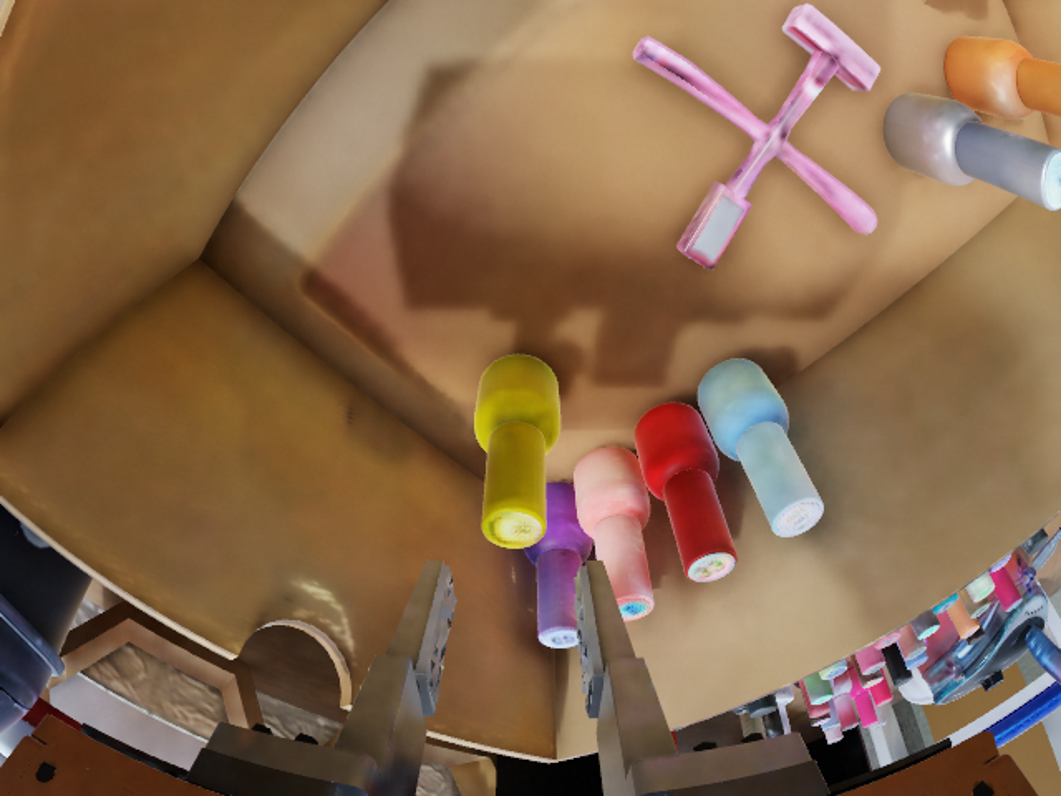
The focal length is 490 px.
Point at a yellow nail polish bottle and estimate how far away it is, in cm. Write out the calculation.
Position in the image: (524, 397)
Edges: (476, 404), (559, 404)
Size in pixels = 559 − 476 = 83 px
Actual size ≈ 3.0 cm
Distance from the camera = focal length × actual size ÷ size in pixels = 490 × 3.0 ÷ 83 = 17.7 cm
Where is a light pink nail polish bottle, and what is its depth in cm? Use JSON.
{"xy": [607, 483], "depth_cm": 19.6}
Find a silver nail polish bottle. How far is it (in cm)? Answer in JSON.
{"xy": [914, 148], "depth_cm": 11.7}
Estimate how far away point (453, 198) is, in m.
0.155
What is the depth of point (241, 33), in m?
0.070
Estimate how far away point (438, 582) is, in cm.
11.3
